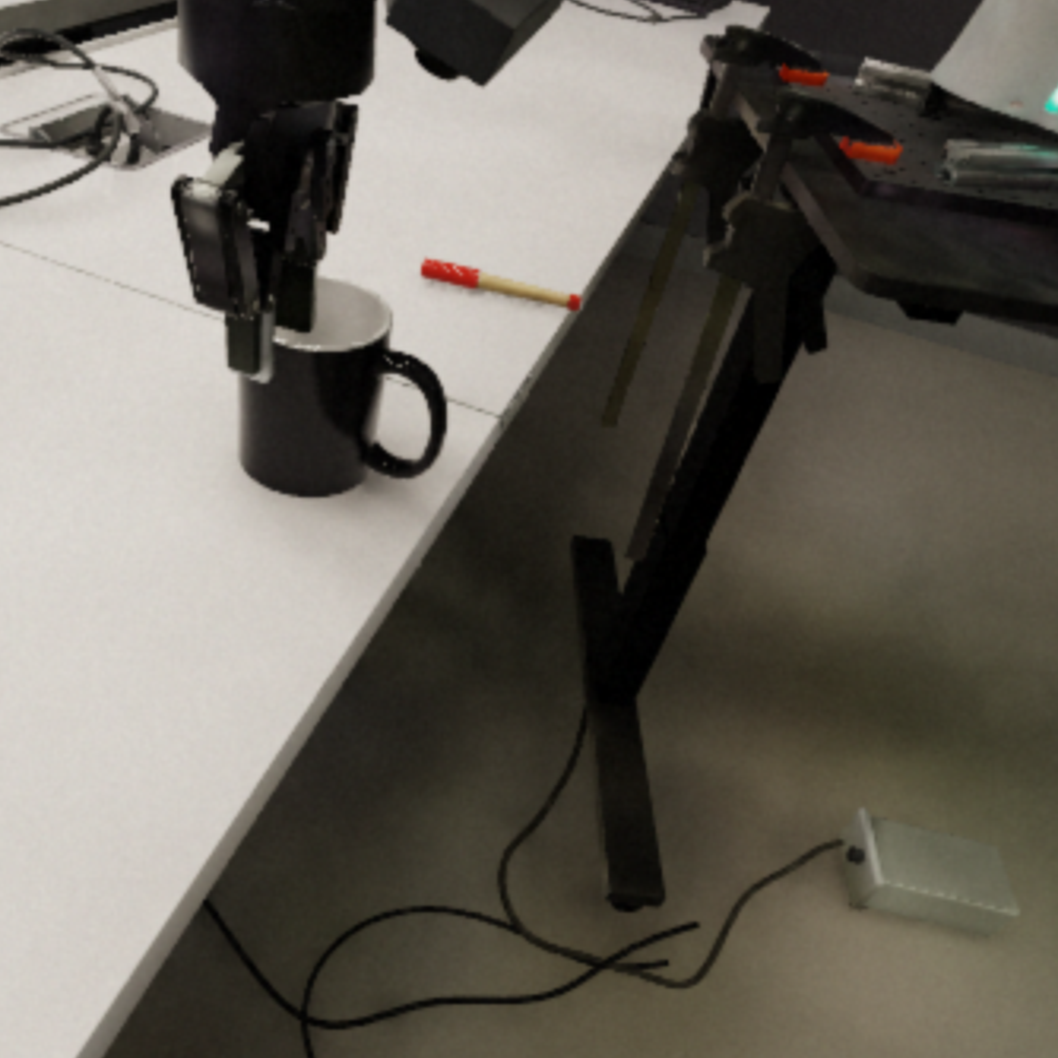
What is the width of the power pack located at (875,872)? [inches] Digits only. 5
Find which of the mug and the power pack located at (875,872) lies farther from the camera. power pack
